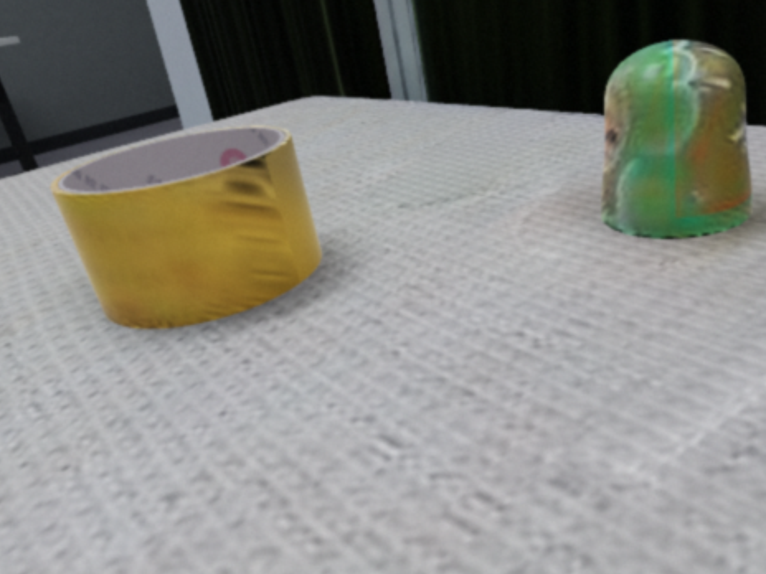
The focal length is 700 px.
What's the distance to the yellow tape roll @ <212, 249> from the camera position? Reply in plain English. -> It's about 240 mm away.
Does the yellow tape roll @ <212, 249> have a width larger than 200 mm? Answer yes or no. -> no
